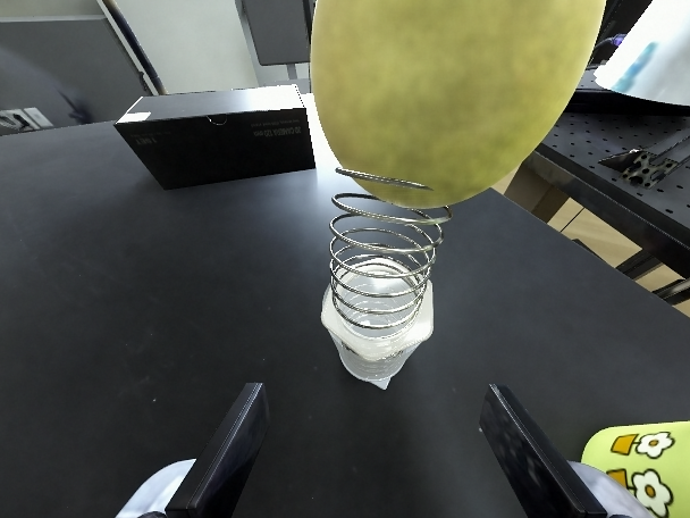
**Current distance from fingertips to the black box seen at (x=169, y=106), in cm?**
37.6 cm

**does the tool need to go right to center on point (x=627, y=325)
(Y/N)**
Y

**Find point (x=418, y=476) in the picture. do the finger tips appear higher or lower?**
higher

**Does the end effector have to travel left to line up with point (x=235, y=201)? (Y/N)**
Y

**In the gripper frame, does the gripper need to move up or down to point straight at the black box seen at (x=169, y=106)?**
up

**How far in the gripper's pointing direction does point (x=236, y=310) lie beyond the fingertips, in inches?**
3.3 in

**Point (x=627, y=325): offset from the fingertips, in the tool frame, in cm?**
right 20.7 cm; down 2.0 cm; forward 7.4 cm

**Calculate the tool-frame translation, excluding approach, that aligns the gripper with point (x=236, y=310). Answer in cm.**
left 11.0 cm; down 1.2 cm

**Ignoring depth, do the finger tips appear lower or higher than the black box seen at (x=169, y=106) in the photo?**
lower

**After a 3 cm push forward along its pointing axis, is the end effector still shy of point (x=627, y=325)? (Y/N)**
Y

